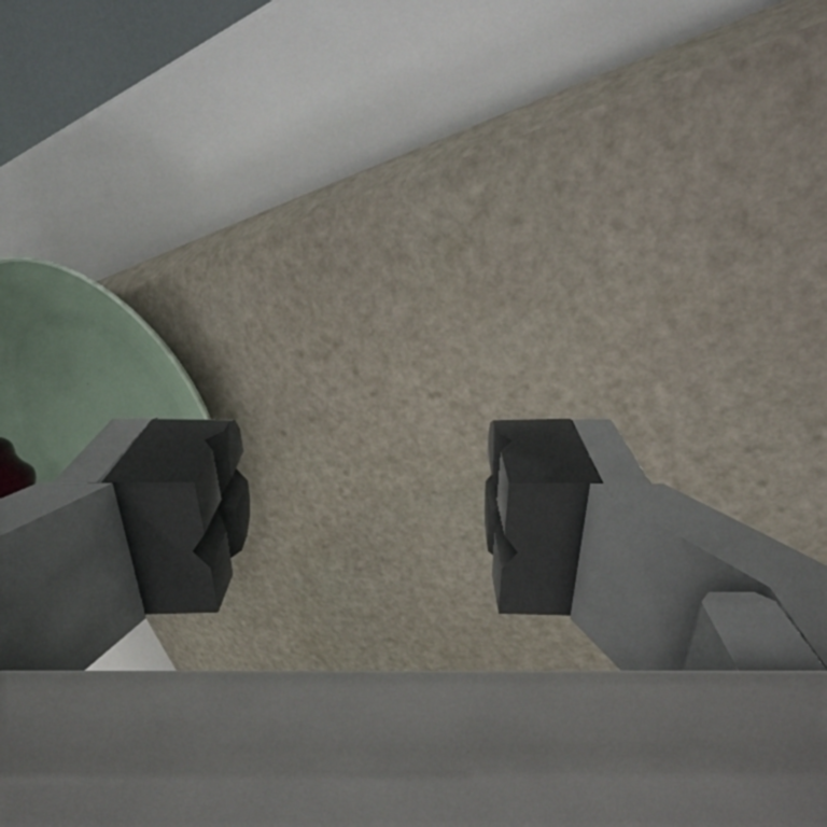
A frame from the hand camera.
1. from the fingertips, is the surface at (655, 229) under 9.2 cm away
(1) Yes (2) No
(2) No
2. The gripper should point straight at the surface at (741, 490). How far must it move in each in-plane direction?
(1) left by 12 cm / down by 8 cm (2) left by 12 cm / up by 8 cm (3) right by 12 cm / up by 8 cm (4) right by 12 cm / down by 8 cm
(4) right by 12 cm / down by 8 cm
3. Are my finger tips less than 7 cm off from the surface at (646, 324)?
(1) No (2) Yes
(1) No
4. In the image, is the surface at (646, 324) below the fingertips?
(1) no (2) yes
(1) no
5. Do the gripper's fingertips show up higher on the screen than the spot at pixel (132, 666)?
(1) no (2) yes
(2) yes
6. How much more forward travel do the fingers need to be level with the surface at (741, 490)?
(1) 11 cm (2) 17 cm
(1) 11 cm
